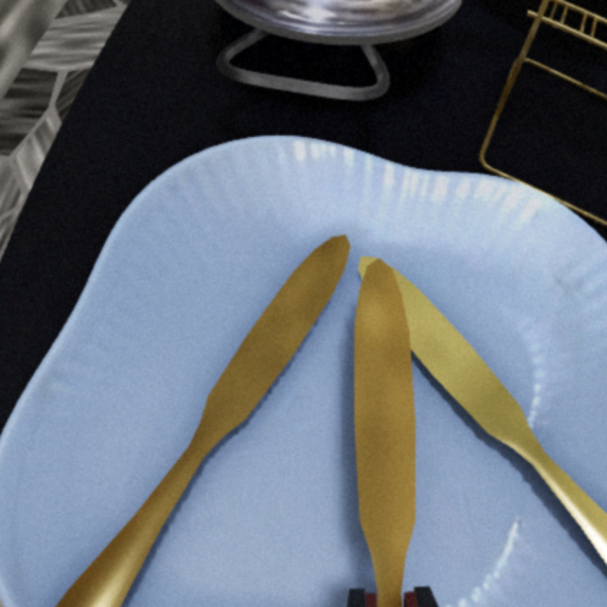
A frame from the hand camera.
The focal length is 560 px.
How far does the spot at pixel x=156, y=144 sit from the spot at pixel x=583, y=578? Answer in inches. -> Best guess: 11.5in.
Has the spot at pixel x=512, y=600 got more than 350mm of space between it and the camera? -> no
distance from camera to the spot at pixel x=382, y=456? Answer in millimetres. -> Maybe 172mm.
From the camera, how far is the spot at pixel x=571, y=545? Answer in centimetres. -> About 19.4cm.
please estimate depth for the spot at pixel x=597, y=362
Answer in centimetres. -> About 22.6cm.
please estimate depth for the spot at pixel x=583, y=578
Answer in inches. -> The camera is 7.3in from the spot at pixel x=583, y=578.
